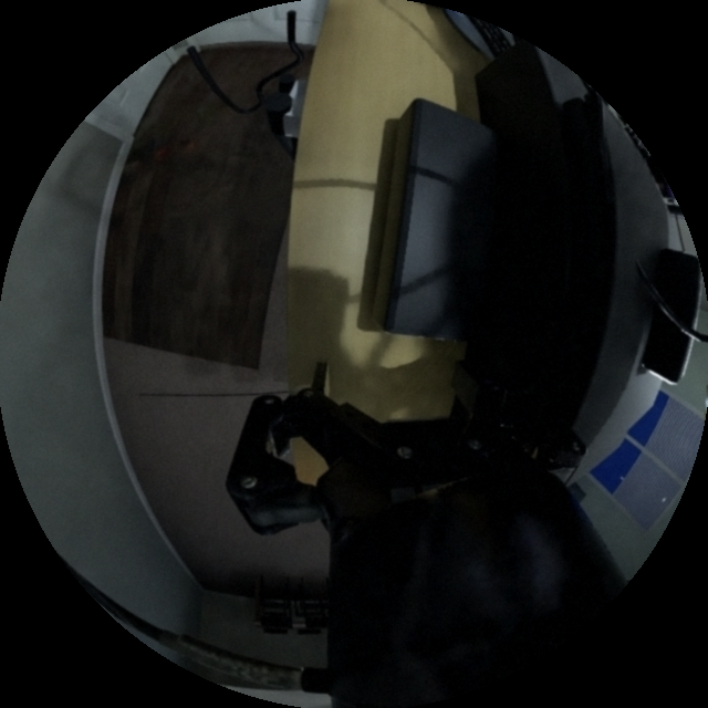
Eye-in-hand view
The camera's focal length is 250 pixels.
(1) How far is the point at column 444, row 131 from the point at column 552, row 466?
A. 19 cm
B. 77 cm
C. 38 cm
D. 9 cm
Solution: A
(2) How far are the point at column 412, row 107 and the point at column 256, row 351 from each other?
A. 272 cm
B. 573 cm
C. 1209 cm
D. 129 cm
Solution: D
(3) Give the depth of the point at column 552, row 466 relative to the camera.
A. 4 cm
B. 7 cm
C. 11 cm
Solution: B
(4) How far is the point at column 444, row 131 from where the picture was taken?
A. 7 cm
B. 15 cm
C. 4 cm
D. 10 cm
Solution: D
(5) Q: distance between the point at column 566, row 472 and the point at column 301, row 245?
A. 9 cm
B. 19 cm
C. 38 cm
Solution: B
